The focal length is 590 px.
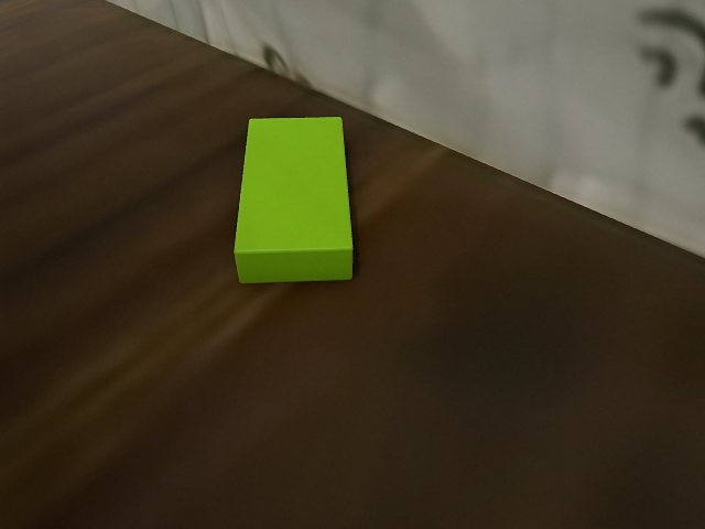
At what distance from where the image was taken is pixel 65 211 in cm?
15.9

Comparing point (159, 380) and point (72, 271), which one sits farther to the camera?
point (72, 271)

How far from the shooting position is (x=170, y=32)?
23.5 cm

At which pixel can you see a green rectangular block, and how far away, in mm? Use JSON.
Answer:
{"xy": [296, 192], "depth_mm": 148}

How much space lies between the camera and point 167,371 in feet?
0.406

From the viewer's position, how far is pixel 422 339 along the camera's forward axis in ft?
0.428

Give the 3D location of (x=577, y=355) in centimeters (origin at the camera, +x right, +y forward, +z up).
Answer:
(4.9, 12.8, -2.0)

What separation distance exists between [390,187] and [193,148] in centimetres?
6.2

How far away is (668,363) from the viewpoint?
0.417ft

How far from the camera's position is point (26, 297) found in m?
0.138

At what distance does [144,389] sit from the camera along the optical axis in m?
0.121

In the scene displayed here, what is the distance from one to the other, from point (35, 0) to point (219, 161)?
15.1 centimetres

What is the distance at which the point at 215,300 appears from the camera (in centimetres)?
13.8

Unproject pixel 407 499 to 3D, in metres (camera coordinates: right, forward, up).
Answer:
(0.010, 0.106, -0.042)

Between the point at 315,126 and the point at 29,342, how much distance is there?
0.092m

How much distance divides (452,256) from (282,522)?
0.250 feet

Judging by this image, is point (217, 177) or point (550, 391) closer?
point (550, 391)
